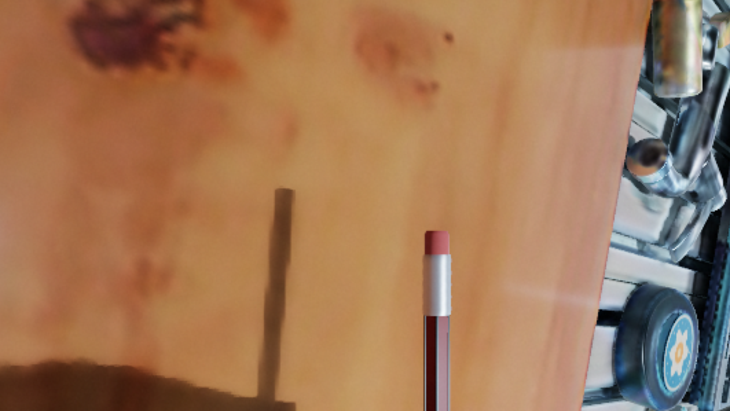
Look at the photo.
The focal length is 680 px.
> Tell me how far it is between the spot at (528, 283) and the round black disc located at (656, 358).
about 133 millimeters
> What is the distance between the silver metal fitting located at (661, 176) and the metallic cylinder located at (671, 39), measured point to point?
about 76 millimeters
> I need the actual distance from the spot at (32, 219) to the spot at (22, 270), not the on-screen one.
about 11 millimeters
